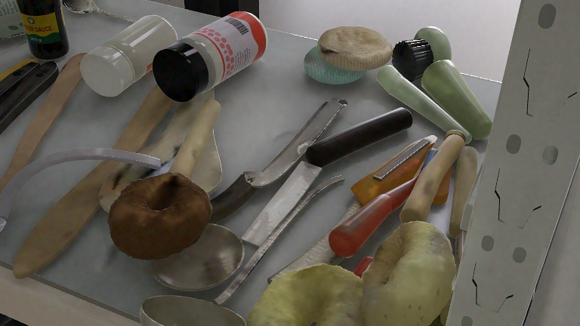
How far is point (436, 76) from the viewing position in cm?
76.0

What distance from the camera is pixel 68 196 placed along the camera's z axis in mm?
643

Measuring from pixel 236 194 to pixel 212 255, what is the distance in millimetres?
71

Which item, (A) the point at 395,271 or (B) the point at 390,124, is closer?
(A) the point at 395,271

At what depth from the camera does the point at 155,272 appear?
56.7 centimetres

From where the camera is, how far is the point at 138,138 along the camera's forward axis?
716mm

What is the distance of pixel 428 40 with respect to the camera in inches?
31.36

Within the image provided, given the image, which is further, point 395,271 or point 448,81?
point 448,81

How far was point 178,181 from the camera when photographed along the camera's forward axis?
0.599 m

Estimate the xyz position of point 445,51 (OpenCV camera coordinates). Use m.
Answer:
(0.177, -0.127, 0.785)

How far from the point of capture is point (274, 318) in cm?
48.9

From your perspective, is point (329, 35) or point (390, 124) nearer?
point (390, 124)

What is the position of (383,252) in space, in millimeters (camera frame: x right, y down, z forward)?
(73, 70, 541)

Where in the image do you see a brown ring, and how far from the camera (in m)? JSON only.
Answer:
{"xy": [177, 206], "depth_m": 0.566}

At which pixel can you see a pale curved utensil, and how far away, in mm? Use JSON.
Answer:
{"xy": [140, 161], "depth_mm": 658}

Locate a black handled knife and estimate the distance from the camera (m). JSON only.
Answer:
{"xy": [338, 147], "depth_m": 0.684}

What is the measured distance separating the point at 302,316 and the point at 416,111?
0.340 metres

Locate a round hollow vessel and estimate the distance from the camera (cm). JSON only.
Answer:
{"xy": [161, 312], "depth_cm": 52.3}

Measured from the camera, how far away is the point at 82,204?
24.98 inches

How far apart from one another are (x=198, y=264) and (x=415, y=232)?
184mm

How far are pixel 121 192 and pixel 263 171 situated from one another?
0.142 meters
